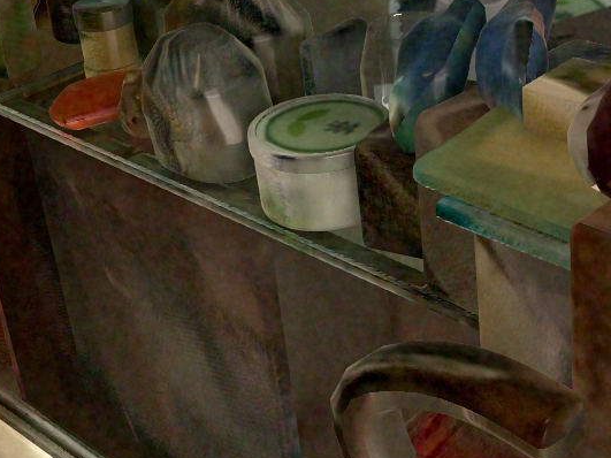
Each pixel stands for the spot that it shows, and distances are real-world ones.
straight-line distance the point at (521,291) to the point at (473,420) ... 0.14 metres
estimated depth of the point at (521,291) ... 0.66 metres
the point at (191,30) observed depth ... 0.95 metres
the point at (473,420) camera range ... 0.54 metres
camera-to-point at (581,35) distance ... 0.86 metres
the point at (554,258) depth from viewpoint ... 0.59 metres
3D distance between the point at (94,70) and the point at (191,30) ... 0.21 metres
